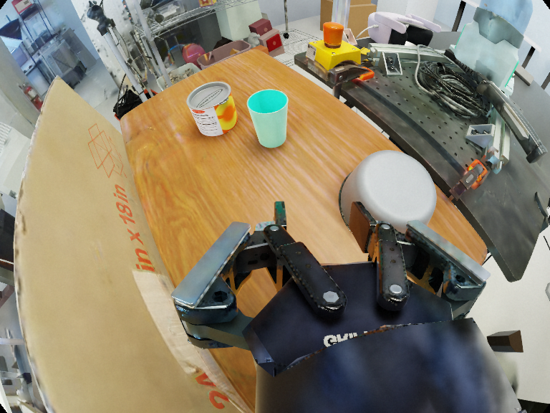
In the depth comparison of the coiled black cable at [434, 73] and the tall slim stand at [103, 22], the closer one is the coiled black cable.
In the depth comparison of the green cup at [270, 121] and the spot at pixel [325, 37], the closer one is the green cup at [270, 121].
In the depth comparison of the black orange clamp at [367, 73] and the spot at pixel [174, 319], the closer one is the spot at pixel [174, 319].
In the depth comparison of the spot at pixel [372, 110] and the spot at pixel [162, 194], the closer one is the spot at pixel [162, 194].
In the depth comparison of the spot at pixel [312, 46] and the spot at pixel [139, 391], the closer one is the spot at pixel [139, 391].
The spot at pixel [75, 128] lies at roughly 0.259m from the camera.
